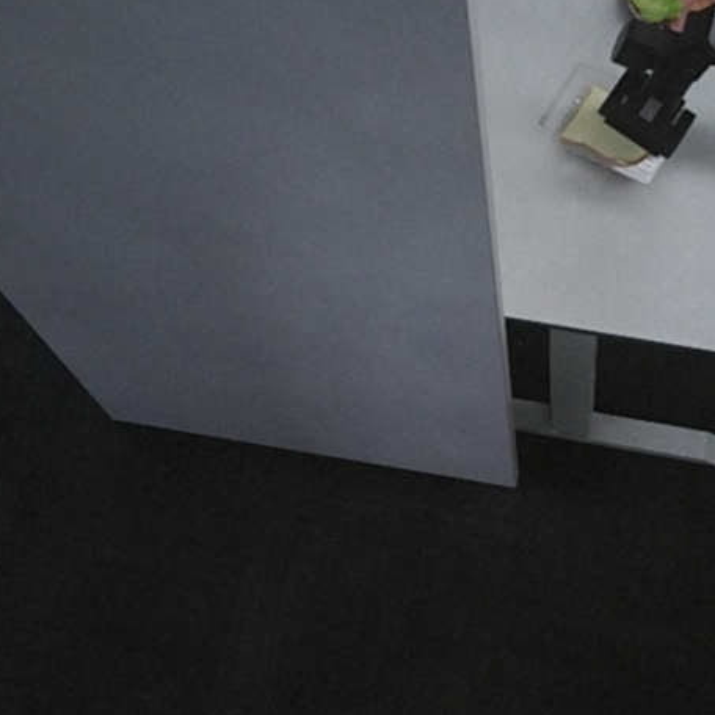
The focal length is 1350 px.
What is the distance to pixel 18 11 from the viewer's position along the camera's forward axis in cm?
145.6

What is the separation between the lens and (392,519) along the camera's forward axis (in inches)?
105.32

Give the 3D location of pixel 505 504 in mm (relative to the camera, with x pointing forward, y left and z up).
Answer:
(2655, -292, -289)

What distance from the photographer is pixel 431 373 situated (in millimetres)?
2184

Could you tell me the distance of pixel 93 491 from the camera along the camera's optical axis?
9.140ft

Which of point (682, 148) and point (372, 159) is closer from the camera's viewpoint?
point (372, 159)

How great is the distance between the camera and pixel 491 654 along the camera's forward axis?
2.547m

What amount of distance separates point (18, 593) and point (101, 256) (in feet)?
3.168

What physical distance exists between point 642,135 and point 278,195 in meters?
0.518

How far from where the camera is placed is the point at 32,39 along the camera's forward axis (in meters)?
1.504

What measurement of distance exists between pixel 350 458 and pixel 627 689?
698 millimetres

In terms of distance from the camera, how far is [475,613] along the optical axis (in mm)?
2581

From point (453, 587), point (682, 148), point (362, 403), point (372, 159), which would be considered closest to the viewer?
point (372, 159)

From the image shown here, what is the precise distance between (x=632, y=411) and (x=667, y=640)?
18.02 inches

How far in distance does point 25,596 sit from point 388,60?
5.555ft

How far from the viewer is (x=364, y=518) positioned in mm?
2684

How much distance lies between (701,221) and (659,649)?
90.0 centimetres

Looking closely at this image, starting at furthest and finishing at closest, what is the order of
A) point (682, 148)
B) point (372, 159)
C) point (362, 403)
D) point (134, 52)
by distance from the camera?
point (362, 403) > point (682, 148) > point (372, 159) > point (134, 52)

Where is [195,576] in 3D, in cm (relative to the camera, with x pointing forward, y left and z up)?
(268.7, 31.7, -42.8)

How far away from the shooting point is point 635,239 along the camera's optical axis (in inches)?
79.41

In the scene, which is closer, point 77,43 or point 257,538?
point 77,43

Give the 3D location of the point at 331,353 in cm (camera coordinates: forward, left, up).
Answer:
(220.0, 4.2, 0.7)
